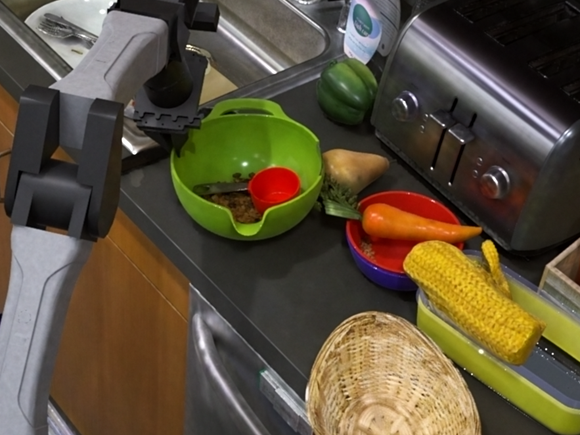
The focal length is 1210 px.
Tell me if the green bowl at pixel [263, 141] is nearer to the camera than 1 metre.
No
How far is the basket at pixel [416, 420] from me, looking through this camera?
1.31 metres
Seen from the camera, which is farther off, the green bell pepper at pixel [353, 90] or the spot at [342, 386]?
The green bell pepper at pixel [353, 90]
